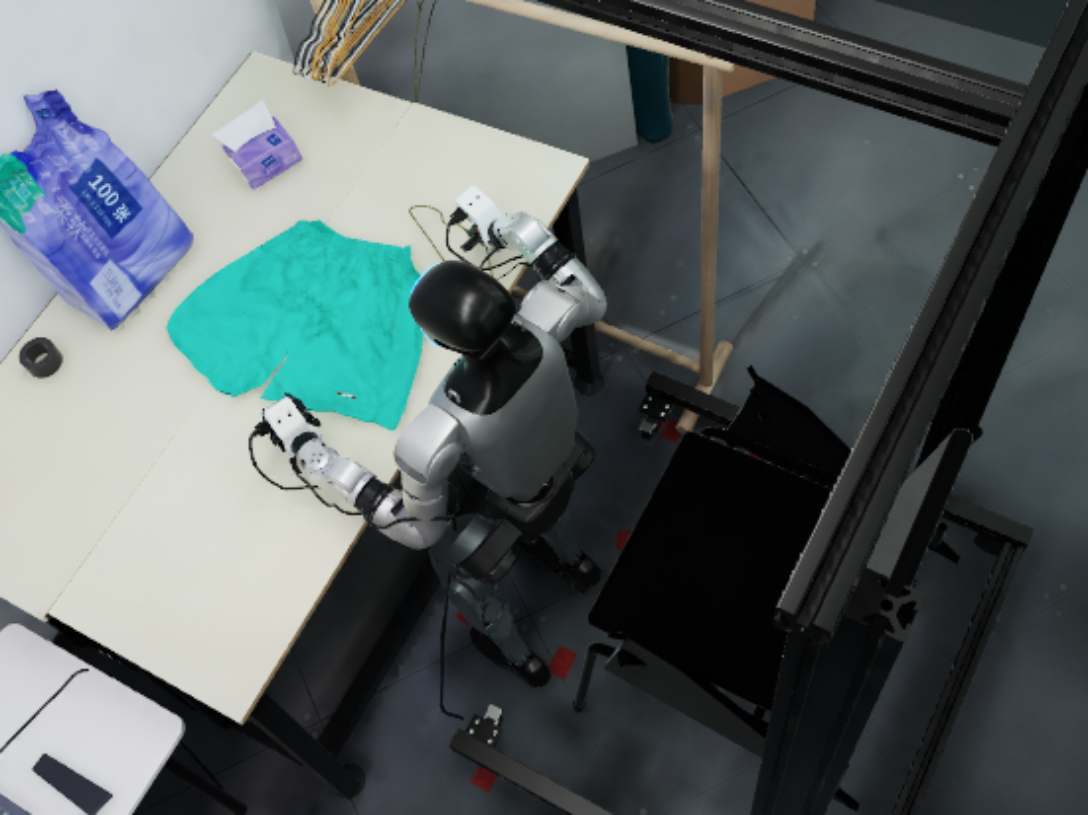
Out of the large purple package and the wooden clothes rack located at column 717, row 360, which one is the farther away?
=> the wooden clothes rack
check: width of the large purple package < 0.2 meters? Reply YES or NO.
=> NO
Does a 0.05 meters opening suffice to grasp the small purple tissue pack located at column 249, row 145 across its width? Reply YES or NO.
=> NO
